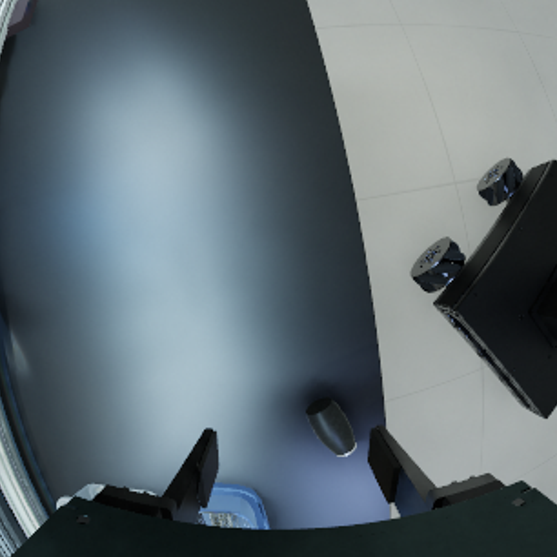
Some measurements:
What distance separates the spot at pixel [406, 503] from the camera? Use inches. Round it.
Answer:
Around 4 in
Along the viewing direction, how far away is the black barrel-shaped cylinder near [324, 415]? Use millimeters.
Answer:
Around 227 mm
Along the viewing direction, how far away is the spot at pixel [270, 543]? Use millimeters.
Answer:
Around 74 mm
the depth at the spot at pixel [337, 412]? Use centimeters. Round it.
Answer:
Around 23 cm
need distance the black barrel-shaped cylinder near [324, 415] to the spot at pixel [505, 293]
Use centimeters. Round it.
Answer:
Around 71 cm
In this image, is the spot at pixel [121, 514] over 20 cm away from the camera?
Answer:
No
